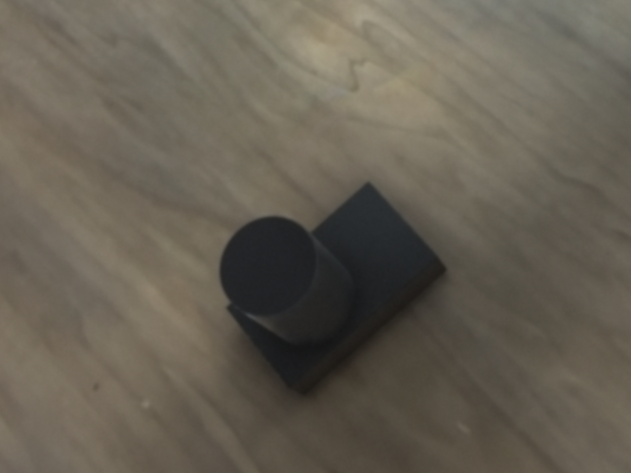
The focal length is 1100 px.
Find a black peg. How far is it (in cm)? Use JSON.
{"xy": [300, 297], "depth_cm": 57.6}
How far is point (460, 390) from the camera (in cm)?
64.1
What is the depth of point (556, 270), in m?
0.645
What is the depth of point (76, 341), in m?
0.725
